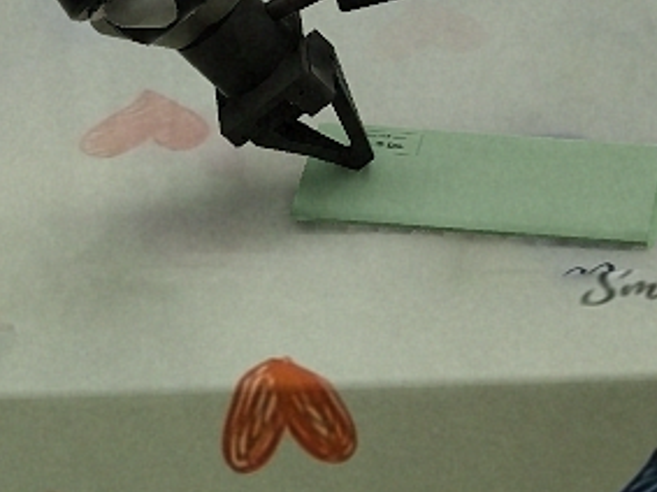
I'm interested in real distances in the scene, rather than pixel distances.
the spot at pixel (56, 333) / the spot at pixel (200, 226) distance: 0.14 m
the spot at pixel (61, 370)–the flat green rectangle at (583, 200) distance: 0.34 m
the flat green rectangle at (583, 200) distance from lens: 2.97 m
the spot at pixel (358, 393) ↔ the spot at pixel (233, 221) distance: 0.19 m
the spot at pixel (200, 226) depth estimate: 2.97 m
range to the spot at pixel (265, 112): 2.92 m
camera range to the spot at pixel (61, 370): 2.85 m
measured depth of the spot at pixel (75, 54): 3.14 m
